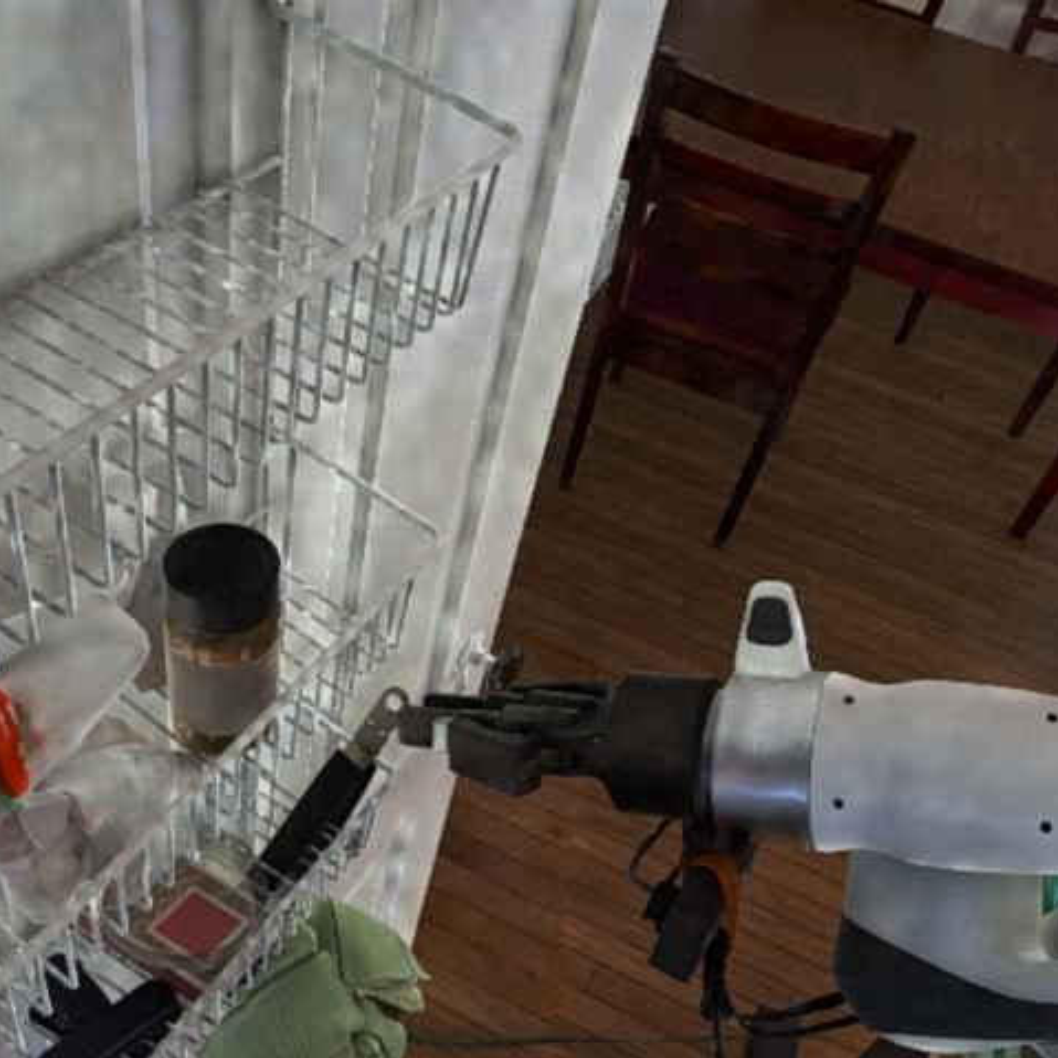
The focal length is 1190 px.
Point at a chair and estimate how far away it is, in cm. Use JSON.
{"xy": [754, 314], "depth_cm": 236.7}
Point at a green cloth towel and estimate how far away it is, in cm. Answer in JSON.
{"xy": [310, 1023], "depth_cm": 84.2}
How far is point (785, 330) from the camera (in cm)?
234.6
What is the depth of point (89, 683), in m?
0.414
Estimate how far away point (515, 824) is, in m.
2.028
